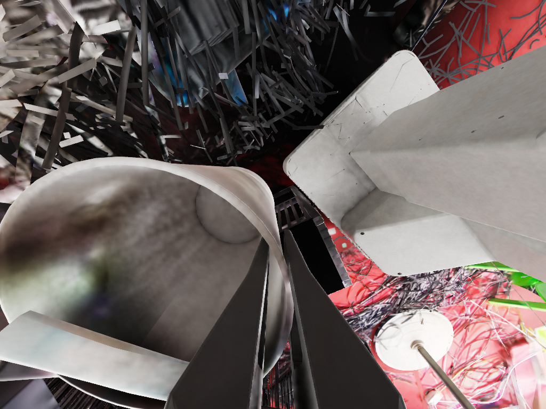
depth of the small white block at (x=435, y=398) relative to the scattered black strips at (x=159, y=9), how much more
(Unit: mm) 897
For the spot at (x=86, y=395) and the spot at (x=5, y=31), how much farther from the camera is the first in mm? 433
Please compare the spot at (x=124, y=149) and the spot at (x=404, y=130) and say which is nearer to the camera. spot at (x=404, y=130)
The spot at (x=233, y=269) or the spot at (x=336, y=252): which one is farther away from the camera? spot at (x=336, y=252)
distance from camera to the spot at (x=168, y=3) in mm? 255
How far is the spot at (x=5, y=31) located from the small white block at (x=435, y=398) in mm? 2142
In three-dimensional space, how far apart are the spot at (x=233, y=269) and the scattered black strips at (x=159, y=9) in mm? 345
distance the spot at (x=86, y=395) and the spot at (x=404, y=130)
(Unit: mm) 1267
